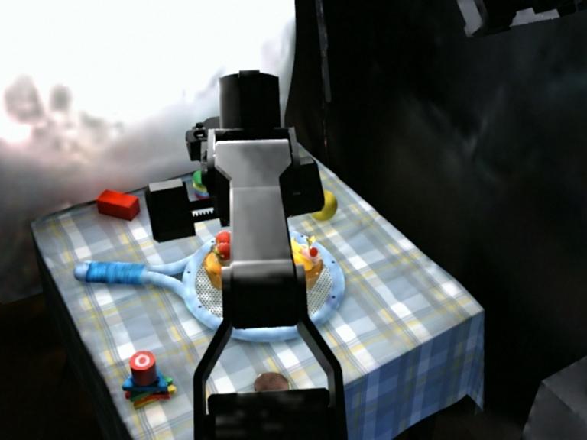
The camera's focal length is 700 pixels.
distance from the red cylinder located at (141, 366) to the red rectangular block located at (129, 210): 0.356m
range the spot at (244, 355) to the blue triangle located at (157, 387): 0.127m
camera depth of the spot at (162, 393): 0.834m
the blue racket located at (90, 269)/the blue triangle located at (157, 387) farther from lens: the blue racket
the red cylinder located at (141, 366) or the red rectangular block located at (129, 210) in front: the red cylinder
